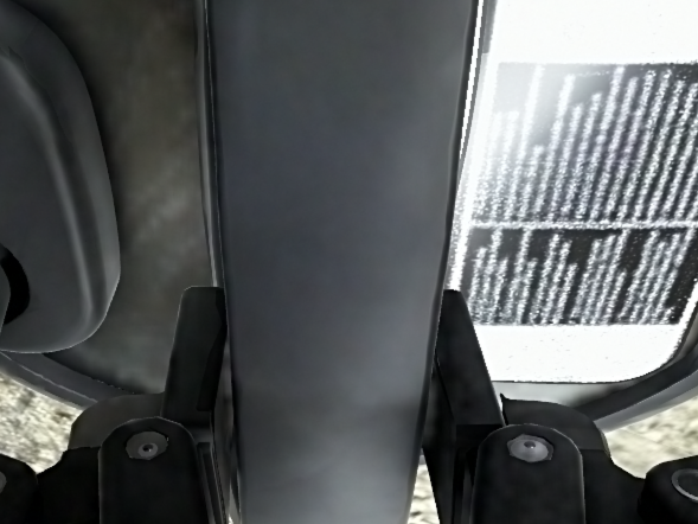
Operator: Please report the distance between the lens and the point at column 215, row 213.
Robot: About 0.19 m.
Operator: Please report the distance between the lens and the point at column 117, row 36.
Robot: About 0.17 m.
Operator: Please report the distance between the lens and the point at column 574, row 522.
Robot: About 0.13 m.
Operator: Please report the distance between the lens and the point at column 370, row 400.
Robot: About 0.15 m.
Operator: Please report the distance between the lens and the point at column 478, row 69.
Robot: About 0.18 m.
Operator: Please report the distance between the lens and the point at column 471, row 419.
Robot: About 0.15 m.
